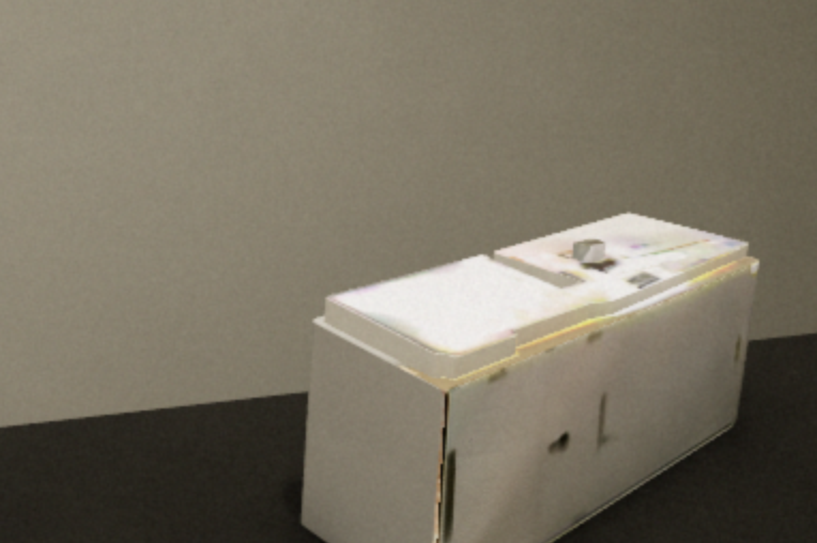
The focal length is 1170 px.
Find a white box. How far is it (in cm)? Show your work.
Location: (593, 364)
Endpoints: (493, 258), (568, 531)
Span in the image = sqrt((568 - 493)**2 + (531 - 258)**2) = 283 px
Actual span ~ 10.9 cm
Depth = focal length * actual span / span in the image = 1170 * 10.9 / 283 = 45.1 cm
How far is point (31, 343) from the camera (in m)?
1.475
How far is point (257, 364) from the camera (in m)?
1.627
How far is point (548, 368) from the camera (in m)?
0.411
